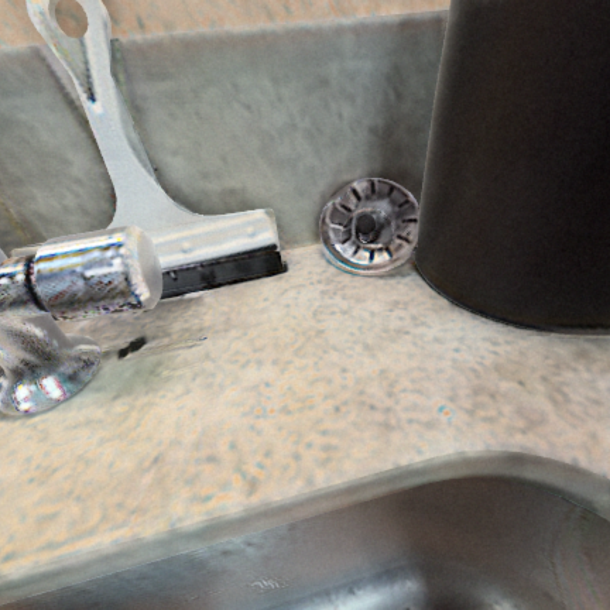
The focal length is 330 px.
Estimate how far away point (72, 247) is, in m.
0.12
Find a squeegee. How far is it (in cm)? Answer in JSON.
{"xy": [211, 246], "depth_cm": 19.4}
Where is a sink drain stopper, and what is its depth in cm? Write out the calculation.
Location: (363, 243)
Edges: (319, 225), (417, 225)
Apparent span = 417 - 319 = 98 px
Physical span ≈ 6.0 cm
Depth = focal length * physical span / apparent span = 330 * 6.0 / 98 = 20.2 cm
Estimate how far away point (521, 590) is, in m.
0.17
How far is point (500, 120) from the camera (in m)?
0.12
